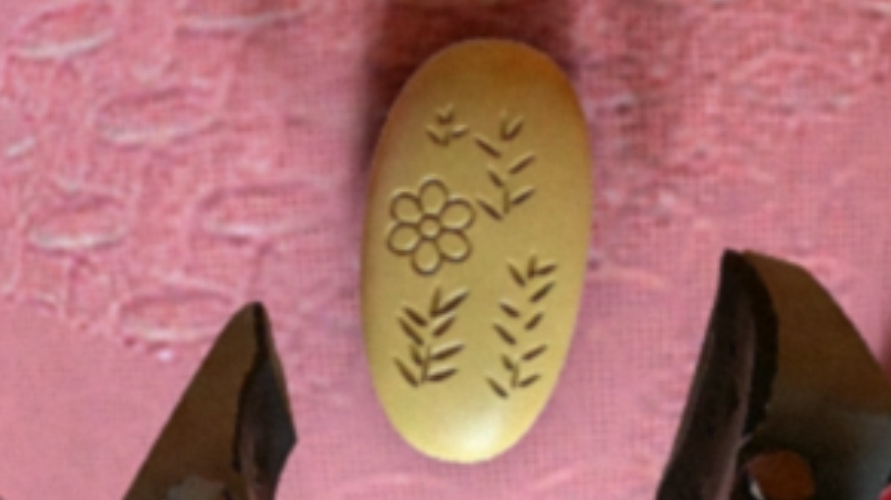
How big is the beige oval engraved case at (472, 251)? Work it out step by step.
Real size ≈ 7.8 cm
Edges: (443, 459), (503, 39)
Size in the image = √((503 - 443)² + (459 - 39)²) = 424 px
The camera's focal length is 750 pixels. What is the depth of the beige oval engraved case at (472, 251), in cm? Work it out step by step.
Depth = focal length × real size / size in the image = 750 × 7.8 / 424 = 13.8 cm
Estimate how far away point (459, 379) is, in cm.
13.3
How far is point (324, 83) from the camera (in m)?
0.149
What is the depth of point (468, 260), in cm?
12.9
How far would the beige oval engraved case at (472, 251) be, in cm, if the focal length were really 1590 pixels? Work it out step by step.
Depth = focal length × real size / size in the image = 1590 × 7.8 / 424 = 29.2 cm
